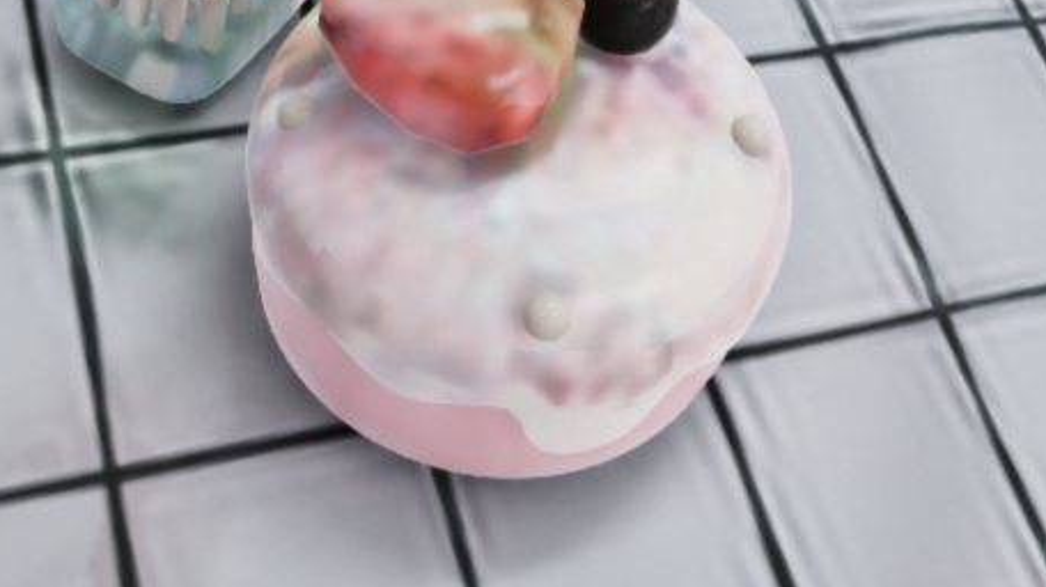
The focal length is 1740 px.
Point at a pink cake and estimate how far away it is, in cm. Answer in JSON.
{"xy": [519, 141], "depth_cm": 19.6}
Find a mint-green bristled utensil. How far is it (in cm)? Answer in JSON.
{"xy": [182, 5], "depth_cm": 22.8}
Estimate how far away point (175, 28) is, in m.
0.231
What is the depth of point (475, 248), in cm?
19.3
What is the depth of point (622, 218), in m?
0.198
